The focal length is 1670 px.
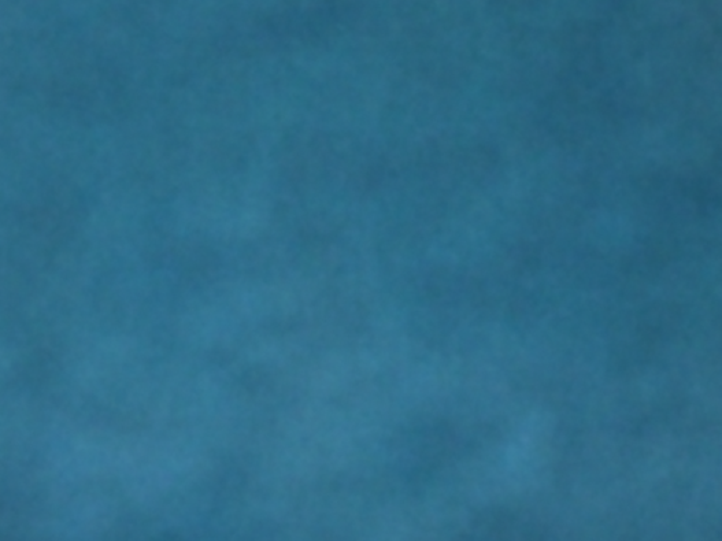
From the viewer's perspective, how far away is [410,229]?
0.711 feet

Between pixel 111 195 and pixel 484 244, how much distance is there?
0.049 m

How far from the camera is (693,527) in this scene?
0.222 m

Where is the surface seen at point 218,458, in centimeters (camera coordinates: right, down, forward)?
(-1.9, 2.5, 21.9)

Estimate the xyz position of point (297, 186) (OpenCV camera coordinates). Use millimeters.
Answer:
(-8, -11, 216)

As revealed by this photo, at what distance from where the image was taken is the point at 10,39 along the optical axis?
21.2cm

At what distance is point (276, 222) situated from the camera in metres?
0.216

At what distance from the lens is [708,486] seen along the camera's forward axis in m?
0.222

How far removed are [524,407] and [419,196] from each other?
31 millimetres

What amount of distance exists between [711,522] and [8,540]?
0.092 metres

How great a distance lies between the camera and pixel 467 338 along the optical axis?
219 millimetres

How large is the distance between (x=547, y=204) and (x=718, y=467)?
0.041 m

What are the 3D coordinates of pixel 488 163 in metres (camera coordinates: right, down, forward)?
(0.016, -0.014, 0.216)

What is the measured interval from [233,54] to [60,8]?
23 millimetres

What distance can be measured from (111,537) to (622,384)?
0.228 feet

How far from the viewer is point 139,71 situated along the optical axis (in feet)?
0.699

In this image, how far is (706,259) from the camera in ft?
0.718

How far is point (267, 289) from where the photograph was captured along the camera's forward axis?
0.217 m
